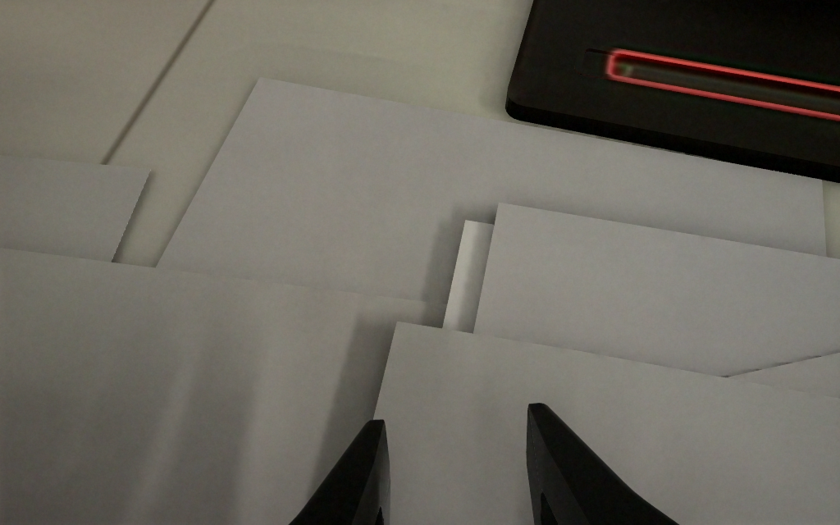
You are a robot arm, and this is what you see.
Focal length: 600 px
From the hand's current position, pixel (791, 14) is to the right.
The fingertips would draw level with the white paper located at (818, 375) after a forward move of five centimetres.
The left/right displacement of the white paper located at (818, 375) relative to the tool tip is ten centimetres right.
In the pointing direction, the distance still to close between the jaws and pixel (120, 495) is three centimetres.
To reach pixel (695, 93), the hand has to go right.
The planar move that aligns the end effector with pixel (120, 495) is nine centimetres left and five centimetres down.
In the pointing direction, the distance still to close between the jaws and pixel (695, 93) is fourteen centimetres.
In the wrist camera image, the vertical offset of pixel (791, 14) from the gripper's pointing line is six centimetres up.
